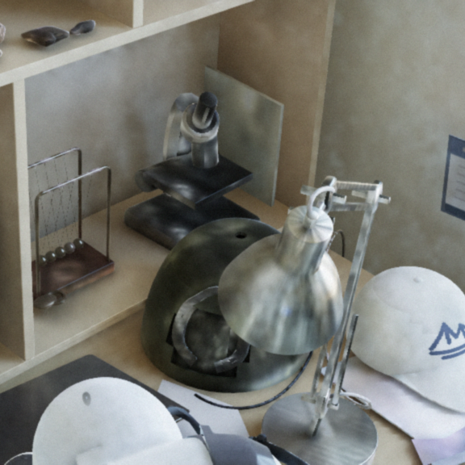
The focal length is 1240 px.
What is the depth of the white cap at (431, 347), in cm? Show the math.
Real span ~ 17.1 cm
Edge pixels: (409, 388), (462, 293)
Span in pixels = sqrt((462 - 409)**2 + (388 - 293)**2) = 109 px
Distance from the camera = focal length * real span / span in pixels = 1240 * 17.1 / 109 = 194.5 cm
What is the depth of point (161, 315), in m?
1.82
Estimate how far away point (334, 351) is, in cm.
162.5
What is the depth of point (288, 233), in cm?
128.7
